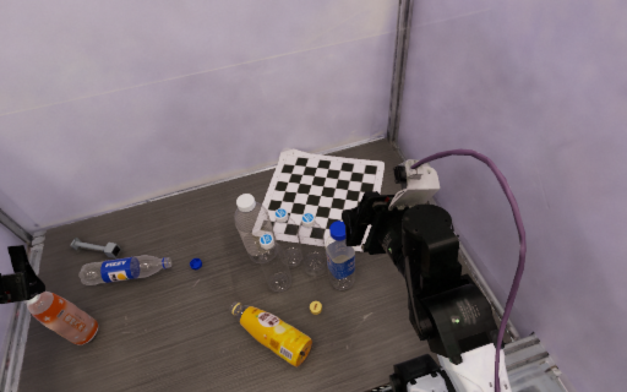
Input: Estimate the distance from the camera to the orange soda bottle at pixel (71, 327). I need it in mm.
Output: ~888 mm.
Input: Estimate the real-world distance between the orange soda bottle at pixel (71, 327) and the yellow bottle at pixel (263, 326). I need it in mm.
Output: ~434 mm.
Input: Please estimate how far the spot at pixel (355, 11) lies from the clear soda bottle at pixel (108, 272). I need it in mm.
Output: ~913 mm.
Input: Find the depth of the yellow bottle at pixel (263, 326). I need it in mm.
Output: ~876 mm.
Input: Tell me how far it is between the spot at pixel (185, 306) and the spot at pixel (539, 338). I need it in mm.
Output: ~827 mm.
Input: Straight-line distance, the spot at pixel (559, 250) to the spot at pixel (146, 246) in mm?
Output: ~1002 mm.
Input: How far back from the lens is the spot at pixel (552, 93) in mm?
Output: ~639 mm.
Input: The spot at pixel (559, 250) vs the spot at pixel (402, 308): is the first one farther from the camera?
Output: No.
